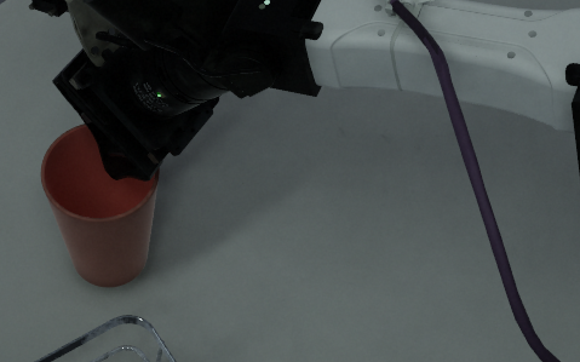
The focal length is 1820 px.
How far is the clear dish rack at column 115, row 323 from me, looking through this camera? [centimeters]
Approx. 130 cm
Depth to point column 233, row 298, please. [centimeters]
Approx. 144 cm
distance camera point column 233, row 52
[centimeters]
Approx. 116 cm
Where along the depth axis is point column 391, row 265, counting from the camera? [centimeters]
Approx. 146 cm
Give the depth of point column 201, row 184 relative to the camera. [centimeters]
Approx. 150 cm
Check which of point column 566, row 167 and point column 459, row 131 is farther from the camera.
Point column 566, row 167
